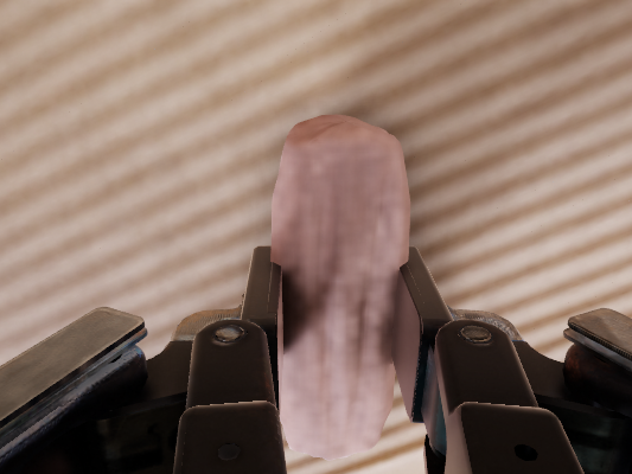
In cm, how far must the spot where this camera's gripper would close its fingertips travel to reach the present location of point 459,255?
3.5

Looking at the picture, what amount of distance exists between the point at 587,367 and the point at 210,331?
5.6cm

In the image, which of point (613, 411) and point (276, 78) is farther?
point (276, 78)

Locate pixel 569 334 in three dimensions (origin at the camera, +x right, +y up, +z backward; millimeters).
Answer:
(39, -15, -87)

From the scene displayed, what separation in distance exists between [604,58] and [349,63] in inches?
2.27

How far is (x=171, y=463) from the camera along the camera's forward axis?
85 mm

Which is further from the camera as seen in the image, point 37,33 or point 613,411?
point 37,33

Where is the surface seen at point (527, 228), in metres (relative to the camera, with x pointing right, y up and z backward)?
(0.053, 0.002, -0.142)

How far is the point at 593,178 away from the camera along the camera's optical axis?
0.452 feet

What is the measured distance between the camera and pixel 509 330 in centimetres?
10.1

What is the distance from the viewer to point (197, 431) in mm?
61

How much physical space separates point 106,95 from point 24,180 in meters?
0.030

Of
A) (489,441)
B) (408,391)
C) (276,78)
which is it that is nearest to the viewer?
(489,441)

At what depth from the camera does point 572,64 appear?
128mm

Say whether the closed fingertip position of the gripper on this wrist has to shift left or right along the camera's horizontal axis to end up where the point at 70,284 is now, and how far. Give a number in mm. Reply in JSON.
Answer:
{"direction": "left", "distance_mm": 69}

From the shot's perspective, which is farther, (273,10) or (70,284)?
(70,284)

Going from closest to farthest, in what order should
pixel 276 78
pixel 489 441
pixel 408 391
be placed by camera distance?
pixel 489 441, pixel 408 391, pixel 276 78

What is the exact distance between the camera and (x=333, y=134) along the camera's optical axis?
106 millimetres

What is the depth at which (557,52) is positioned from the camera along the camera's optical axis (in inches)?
4.98

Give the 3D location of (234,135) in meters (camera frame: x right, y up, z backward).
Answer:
(-0.019, 0.024, -0.131)

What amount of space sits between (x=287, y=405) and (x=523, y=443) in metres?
0.076

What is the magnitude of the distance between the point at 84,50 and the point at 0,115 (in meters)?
0.026

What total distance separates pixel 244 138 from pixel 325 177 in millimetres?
32

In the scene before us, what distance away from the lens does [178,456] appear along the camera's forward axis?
5.8cm

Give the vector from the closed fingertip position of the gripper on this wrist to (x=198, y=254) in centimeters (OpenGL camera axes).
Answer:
(-3.5, 0.6, -0.8)

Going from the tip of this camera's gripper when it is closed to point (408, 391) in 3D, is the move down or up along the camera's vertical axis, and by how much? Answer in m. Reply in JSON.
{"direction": "down", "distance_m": 0.018}

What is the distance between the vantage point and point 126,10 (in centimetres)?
12.0
